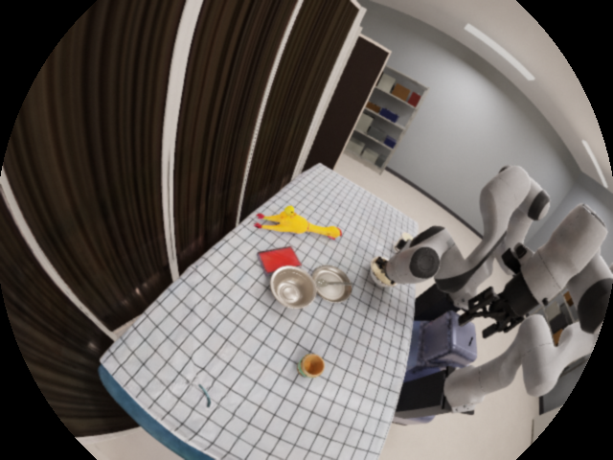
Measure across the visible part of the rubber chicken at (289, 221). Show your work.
Physical size: about 31.7 cm
Edge pixels: (257, 217), (340, 229)
Apparent size = sqrt((340 - 257)^2 + (229 - 217)^2) = 84 px
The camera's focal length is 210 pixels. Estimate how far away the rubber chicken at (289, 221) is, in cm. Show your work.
Depth = focal length * physical size / apparent size = 210 * 31.7 / 84 = 79.2 cm
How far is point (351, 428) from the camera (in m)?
0.358
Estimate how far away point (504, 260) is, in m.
0.281
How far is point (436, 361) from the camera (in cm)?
65.5
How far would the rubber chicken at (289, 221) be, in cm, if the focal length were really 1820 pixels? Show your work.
Depth = focal length * physical size / apparent size = 1820 * 31.7 / 84 = 686.8 cm
